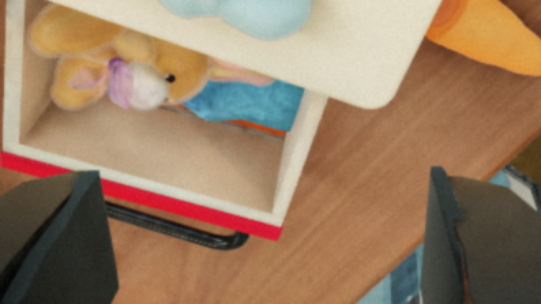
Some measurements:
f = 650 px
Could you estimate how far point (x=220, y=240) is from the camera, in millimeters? 341 mm
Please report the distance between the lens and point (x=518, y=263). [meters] 0.073 m
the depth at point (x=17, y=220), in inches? 3.4 in
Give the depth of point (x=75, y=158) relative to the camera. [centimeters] 25.7 cm
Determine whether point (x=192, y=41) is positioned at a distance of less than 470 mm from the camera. Yes
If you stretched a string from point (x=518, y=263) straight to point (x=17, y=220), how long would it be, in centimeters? 6.3 cm
